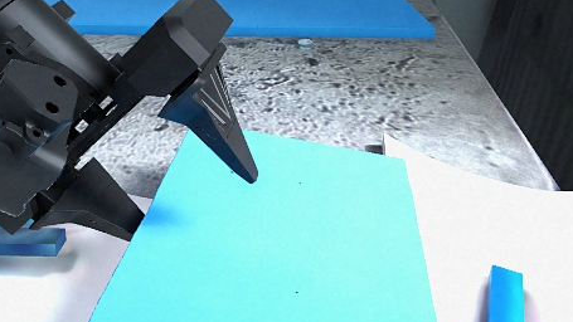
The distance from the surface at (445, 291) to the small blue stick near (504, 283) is four centimetres.
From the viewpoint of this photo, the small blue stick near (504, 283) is thirty-four centimetres away.
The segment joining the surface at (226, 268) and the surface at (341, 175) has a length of fourteen centimetres.
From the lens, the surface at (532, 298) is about thirty-five centimetres away.
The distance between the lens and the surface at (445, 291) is thirty-five centimetres.
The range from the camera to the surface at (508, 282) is thirty-five centimetres.
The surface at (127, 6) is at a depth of eighty-four centimetres.
